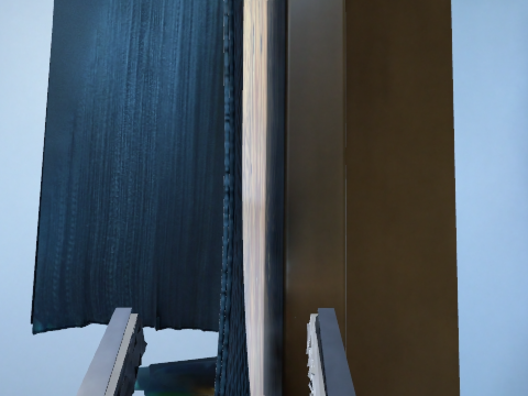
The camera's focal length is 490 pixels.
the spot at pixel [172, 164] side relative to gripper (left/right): left
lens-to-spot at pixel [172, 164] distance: 19.3 in
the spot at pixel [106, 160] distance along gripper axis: 13.0 in
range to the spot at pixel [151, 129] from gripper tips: 15.2 in
